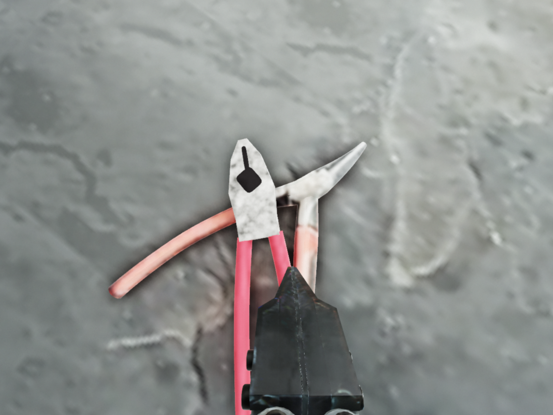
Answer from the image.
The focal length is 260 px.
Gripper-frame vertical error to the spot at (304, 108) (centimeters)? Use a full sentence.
The up/down offset of the spot at (304, 108) from the tool axis, in the gripper's own frame, is 6.7 cm up.
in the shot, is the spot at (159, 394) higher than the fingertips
No.
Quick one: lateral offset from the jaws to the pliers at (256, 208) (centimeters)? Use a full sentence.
Measured sideways from the fingers, the position of the pliers at (256, 208) is 2.0 cm left.
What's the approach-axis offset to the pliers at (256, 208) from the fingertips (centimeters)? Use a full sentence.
The approach depth from the fingertips to the pliers at (256, 208) is about 5.6 cm.
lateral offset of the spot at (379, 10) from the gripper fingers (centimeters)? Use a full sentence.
With respect to the gripper tips, the lateral displacement of the spot at (379, 10) is 7.5 cm right.
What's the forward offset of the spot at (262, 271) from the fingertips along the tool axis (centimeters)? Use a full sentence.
In the gripper's forward direction, the gap from the tips to the spot at (262, 271) measures 5.9 cm.
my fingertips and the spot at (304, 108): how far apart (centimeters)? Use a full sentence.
The distance separating the spot at (304, 108) from the fingertips is 13.3 cm.
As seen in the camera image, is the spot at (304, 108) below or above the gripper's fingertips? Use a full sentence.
The spot at (304, 108) appears above the gripper's fingertips in the camera image.
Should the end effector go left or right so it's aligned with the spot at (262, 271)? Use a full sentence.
Relative to the end effector, the spot at (262, 271) falls on the left.
